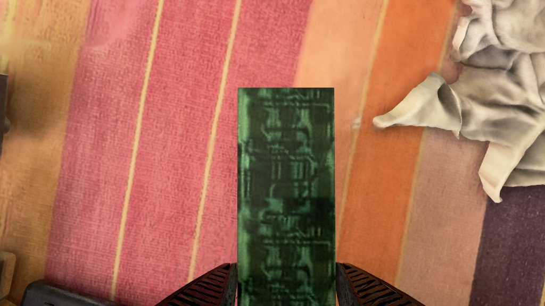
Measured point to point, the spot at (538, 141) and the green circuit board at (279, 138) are 0.148 m apart.
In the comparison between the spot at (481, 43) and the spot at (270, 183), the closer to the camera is the spot at (270, 183).
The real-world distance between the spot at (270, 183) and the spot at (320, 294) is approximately 0.050 m.
